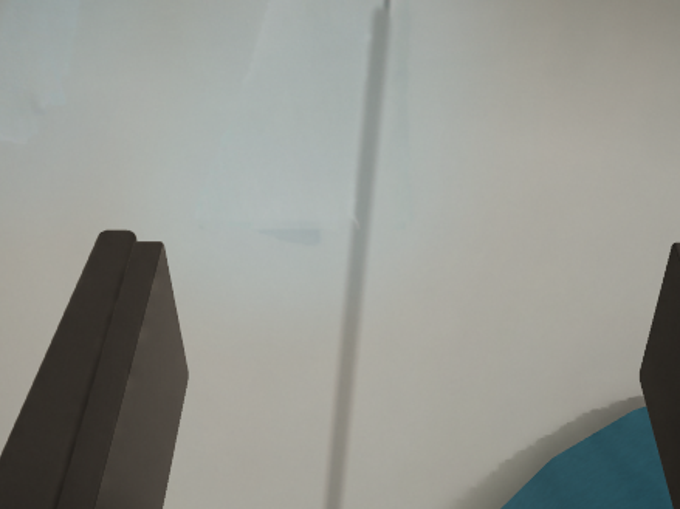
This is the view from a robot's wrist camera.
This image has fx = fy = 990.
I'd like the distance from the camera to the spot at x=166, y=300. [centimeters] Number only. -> 11.1
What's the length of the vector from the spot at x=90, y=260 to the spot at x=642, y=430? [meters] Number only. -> 0.644
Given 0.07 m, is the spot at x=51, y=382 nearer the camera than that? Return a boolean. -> false
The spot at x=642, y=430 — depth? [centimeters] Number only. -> 69.0
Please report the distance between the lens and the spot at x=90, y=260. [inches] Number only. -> 4.2
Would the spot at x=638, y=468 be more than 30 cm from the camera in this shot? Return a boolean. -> true
